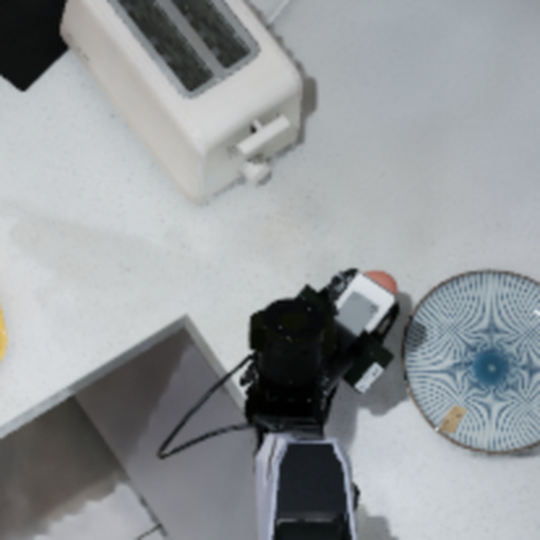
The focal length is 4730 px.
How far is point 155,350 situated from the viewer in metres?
4.776

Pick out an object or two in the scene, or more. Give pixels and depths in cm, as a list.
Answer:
- toaster [178,19]: 441.3 cm

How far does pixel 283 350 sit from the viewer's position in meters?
4.194

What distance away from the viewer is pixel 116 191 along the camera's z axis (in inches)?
178.10

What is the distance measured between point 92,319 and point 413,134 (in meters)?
0.365

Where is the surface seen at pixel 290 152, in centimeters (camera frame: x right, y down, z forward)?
(2.0, -11.3, 455.2)

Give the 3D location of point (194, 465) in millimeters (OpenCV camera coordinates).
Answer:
(-78, 202, 4892)

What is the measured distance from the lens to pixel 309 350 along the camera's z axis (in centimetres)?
419.7

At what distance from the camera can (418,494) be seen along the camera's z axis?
14.600 ft

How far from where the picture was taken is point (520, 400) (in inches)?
176.26

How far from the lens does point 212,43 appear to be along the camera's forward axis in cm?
450.7

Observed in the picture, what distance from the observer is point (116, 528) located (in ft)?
17.351
